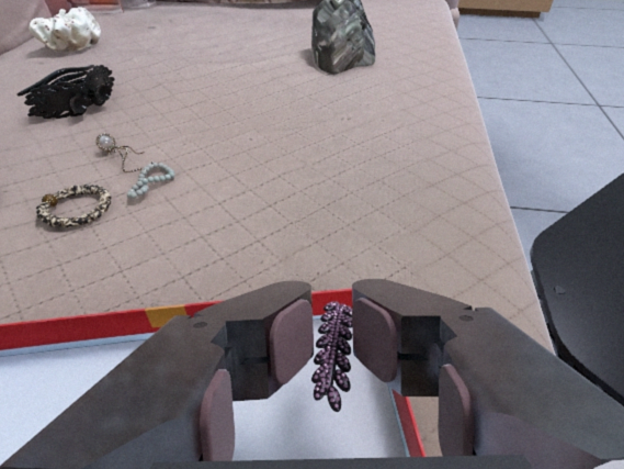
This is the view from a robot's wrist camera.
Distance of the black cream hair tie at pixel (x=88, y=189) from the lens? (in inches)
15.4 in
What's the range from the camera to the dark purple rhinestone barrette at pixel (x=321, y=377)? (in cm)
17.6 cm
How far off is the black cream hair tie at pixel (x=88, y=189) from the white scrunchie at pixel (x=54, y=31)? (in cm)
36.8 cm
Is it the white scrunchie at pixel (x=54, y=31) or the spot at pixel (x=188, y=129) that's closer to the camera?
the spot at pixel (x=188, y=129)
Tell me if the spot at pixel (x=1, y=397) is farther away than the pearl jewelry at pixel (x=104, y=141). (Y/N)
N
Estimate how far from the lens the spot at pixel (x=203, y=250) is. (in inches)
13.5 in
